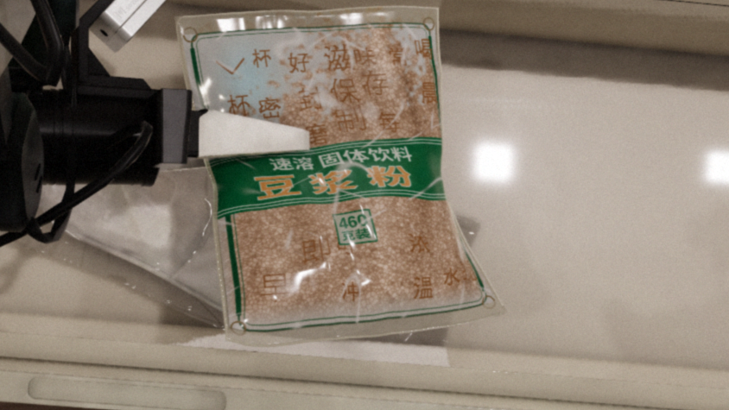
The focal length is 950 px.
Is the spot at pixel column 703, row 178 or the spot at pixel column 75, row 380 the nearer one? spot at pixel column 75, row 380
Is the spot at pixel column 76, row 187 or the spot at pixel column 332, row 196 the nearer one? spot at pixel column 332, row 196
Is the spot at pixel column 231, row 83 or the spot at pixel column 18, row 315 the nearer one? spot at pixel column 231, row 83
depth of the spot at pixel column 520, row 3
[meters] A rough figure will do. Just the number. 0.69
